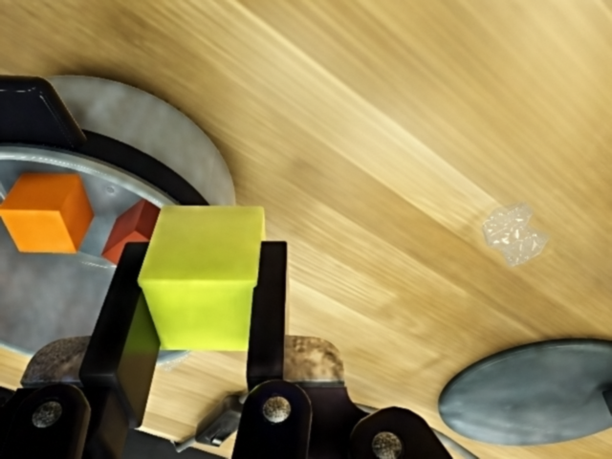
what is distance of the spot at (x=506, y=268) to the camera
~276 mm

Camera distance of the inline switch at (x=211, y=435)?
~381 mm

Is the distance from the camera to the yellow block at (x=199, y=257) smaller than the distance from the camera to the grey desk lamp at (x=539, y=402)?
yes

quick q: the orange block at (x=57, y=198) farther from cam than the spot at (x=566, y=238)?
no

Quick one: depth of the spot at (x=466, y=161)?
~227 mm

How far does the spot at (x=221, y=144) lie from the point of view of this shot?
~223 mm

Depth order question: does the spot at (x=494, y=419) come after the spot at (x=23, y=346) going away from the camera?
yes

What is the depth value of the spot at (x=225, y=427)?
~372 mm

